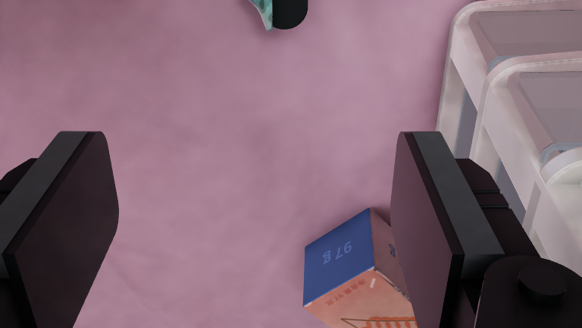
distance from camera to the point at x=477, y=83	0.235 m.
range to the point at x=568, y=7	0.264 m.
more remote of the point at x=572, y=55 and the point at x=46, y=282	The point at x=572, y=55.
